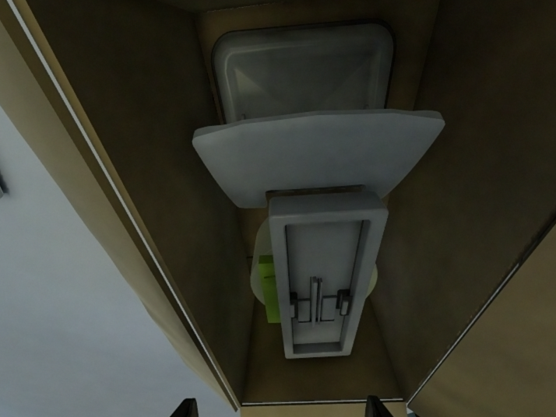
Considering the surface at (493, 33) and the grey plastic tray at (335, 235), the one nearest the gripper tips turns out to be the grey plastic tray.
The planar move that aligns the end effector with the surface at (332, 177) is 22mm right and 91mm up.
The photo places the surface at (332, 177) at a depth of 105mm.
